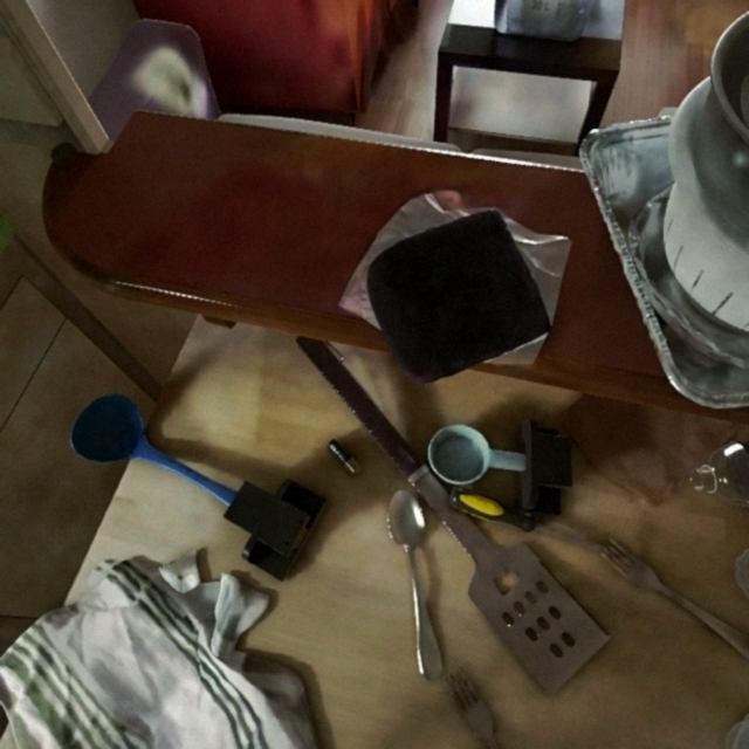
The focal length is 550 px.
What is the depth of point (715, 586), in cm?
58.4
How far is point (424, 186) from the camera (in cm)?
64.6
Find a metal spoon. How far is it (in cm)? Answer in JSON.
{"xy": [402, 507], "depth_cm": 63.0}
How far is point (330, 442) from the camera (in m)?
0.664
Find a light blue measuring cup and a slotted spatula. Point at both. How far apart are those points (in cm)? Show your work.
Light blue measuring cup: at (460, 447), depth ≈ 65.6 cm
Slotted spatula: at (574, 620), depth ≈ 56.4 cm
Gap in the image plane ≈ 19.6 cm
Depth gap = 65.6 - 56.4 = 9.2 cm
Total distance = √(gap in the image plane² + depth gap²) = √(19.6² + 9.2²) = 21.7 cm
